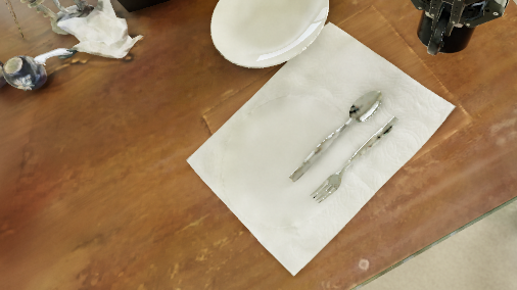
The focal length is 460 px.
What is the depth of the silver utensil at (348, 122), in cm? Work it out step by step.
Actual size ≈ 19.9 cm
Opposite edges: (291, 180), (380, 91)
Size in the image = √((380 − 291)² + (180 − 91)²) = 126 px
Distance from the camera = focal length × actual size ÷ size in the image = 460 × 19.9 ÷ 126 = 72.7 cm
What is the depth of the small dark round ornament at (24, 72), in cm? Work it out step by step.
Actual size ≈ 6.4 cm
Opposite edges: (12, 85), (35, 62)
Size in the image = √((35 − 12)² + (85 − 62)²) = 33 px
Distance from the camera = focal length × actual size ÷ size in the image = 460 × 6.4 ÷ 33 = 89.2 cm
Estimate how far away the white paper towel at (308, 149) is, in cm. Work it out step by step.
Actual size ≈ 35.2 cm
Opposite edges: (239, 219), (393, 65)
Size in the image = √((393 − 239)² + (219 − 65)²) = 218 px
Distance from the camera = focal length × actual size ÷ size in the image = 460 × 35.2 ÷ 218 = 74.3 cm
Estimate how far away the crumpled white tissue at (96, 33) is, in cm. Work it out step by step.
Actual size ≈ 10.3 cm
Opposite edges: (79, 50), (115, 16)
Size in the image = √((115 − 79)² + (50 − 16)²) = 50 px
Distance from the camera = focal length × actual size ÷ size in the image = 460 × 10.3 ÷ 50 = 94.8 cm
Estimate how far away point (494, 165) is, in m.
0.651
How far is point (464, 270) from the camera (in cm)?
136.2
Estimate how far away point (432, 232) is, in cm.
64.1
